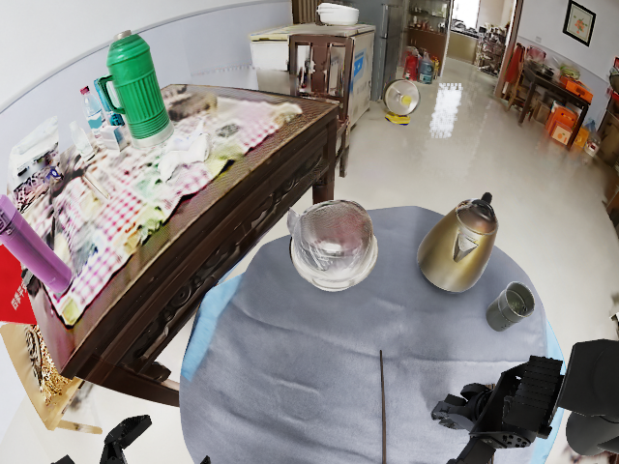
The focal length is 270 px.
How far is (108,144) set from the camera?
25.71 inches

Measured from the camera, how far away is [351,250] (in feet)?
1.562

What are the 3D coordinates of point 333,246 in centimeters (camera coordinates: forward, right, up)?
(47.5, 4.2, -2.7)

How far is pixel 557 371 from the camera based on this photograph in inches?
6.34

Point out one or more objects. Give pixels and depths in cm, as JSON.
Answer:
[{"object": "gold electric kettle", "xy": [472, 220], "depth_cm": 43.1}, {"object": "green thermos flask", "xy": [145, 107], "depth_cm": 56.9}, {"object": "water bottle", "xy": [93, 104], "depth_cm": 59.0}, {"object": "purple bottle", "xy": [26, 238], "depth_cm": 26.2}, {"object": "grey metal utensil holder", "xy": [508, 311], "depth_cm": 42.7}, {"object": "clear plastic bag", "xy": [337, 246], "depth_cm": 47.4}]

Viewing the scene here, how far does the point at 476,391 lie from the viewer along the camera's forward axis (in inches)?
10.36

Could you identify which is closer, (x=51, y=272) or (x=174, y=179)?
(x=51, y=272)

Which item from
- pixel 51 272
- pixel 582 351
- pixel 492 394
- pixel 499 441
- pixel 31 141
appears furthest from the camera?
pixel 31 141

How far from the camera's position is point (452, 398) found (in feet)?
0.978

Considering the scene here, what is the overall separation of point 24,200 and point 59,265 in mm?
441

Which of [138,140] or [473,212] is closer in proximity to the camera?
[473,212]

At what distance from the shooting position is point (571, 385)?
115mm

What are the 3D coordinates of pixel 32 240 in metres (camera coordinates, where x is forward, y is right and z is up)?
(0.276, -0.466, -0.014)

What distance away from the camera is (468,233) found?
0.442 metres

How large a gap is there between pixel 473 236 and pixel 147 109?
0.829m

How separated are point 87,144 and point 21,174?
28.6cm

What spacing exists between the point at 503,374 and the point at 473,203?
314 mm

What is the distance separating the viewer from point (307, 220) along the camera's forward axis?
509 mm
